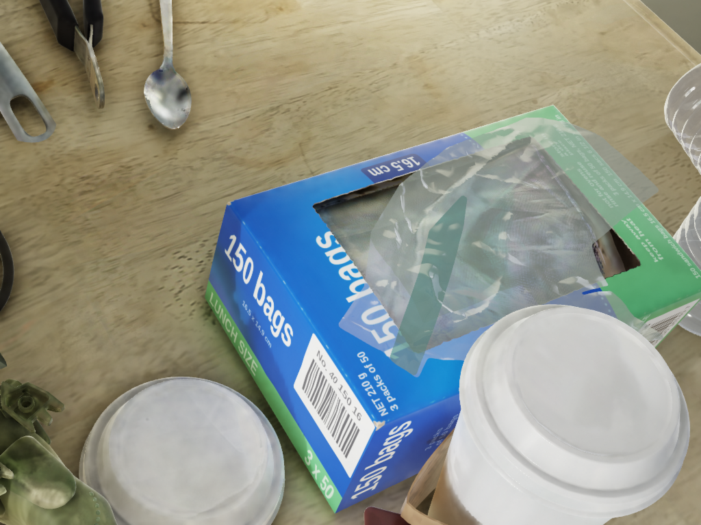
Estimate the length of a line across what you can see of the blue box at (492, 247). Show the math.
Actual size ≈ 21.0 cm
Edges: (251, 375), (639, 170)
Apparent size = √((639 − 251)² + (375 − 170)²) = 439 px
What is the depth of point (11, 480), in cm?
46.8
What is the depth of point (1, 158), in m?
0.624
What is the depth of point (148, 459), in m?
0.511
